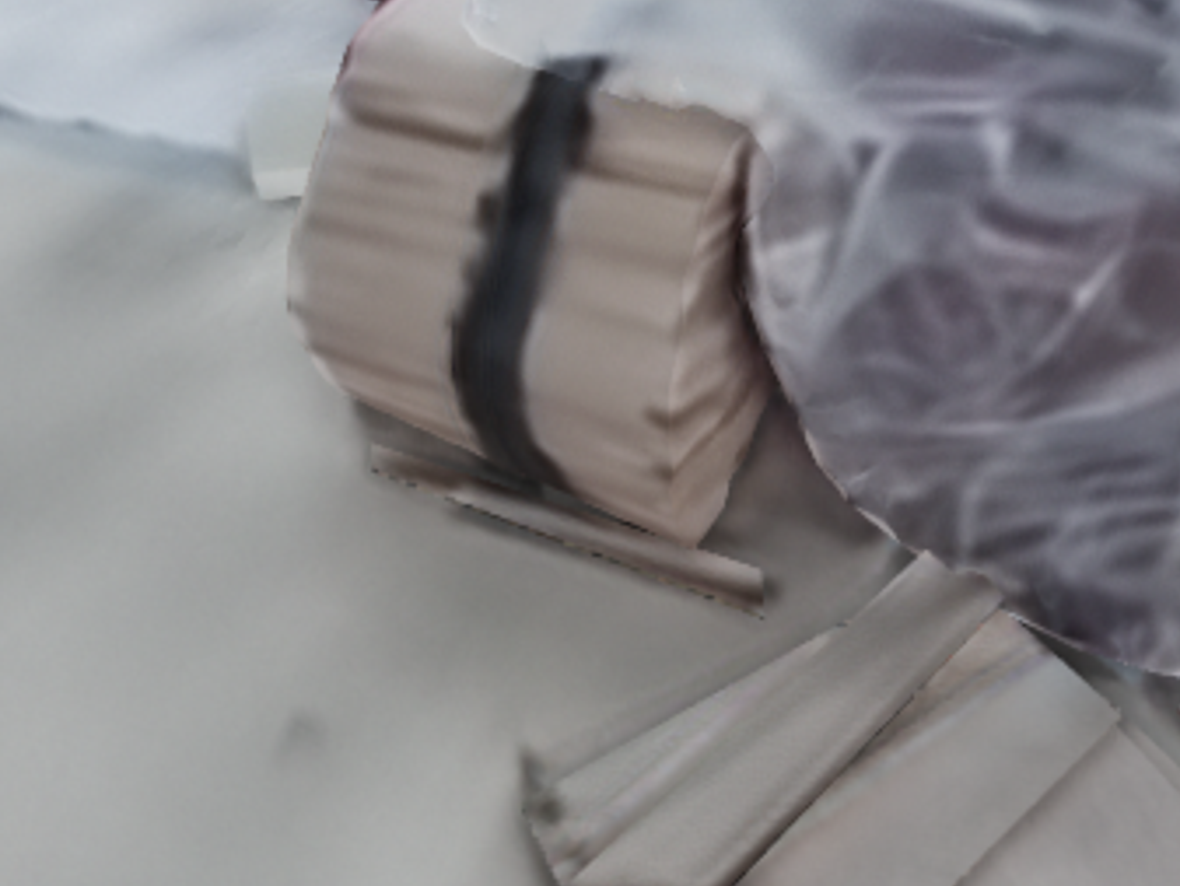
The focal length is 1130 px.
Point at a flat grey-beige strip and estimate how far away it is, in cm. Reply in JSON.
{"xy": [908, 621], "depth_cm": 41.3}
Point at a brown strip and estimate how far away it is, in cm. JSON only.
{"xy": [726, 572], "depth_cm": 46.7}
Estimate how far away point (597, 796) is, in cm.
38.4
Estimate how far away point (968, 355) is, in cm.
40.3
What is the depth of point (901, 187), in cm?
40.8
